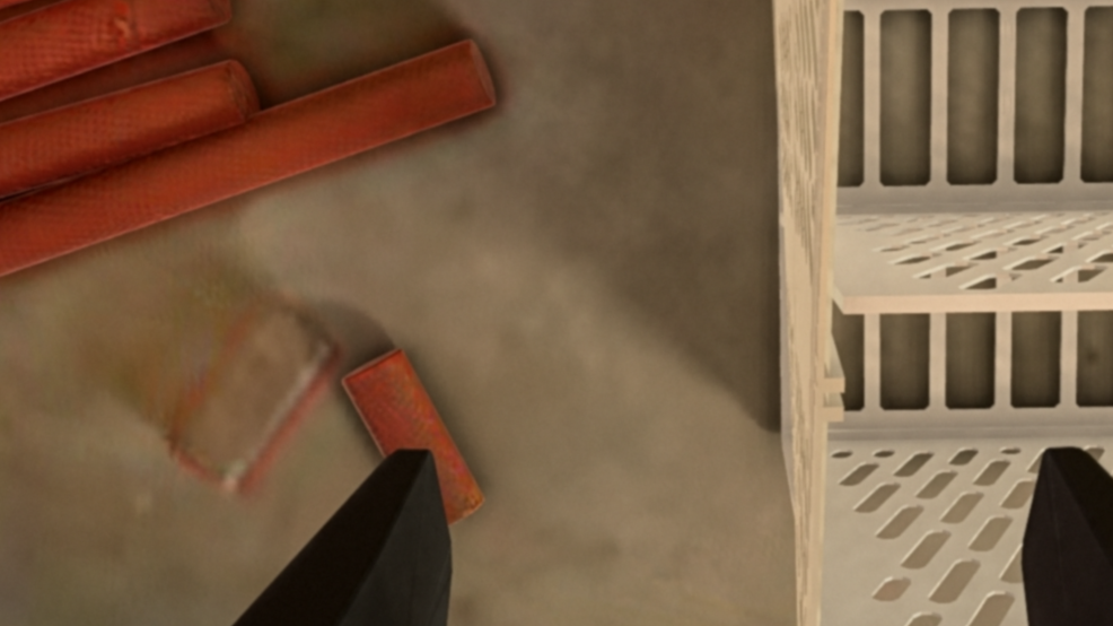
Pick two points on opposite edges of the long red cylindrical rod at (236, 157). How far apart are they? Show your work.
True span ≈ 2.3 cm
Edge pixels: (226, 127), (248, 189)
Apparent span = √((248 - 226)² + (189 - 127)²) = 66 px
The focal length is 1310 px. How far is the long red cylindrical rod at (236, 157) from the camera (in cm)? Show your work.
Distance = focal length × true span / apparent span = 1310 × 2.3 / 66 = 45.7 cm
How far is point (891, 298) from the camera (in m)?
0.219
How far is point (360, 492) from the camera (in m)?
0.096
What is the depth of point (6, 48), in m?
0.446
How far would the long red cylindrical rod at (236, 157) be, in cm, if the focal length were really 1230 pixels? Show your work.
Distance = focal length × true span / apparent span = 1230 × 2.3 / 66 = 42.9 cm
